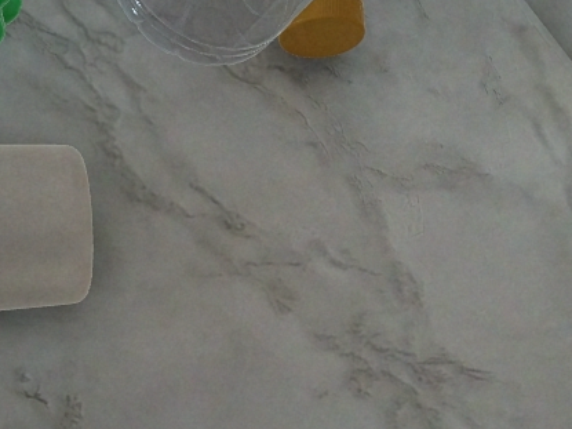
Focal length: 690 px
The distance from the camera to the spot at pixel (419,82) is 36 cm.
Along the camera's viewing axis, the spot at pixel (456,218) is 35 cm out.
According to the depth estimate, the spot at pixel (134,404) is 27 cm from the camera.
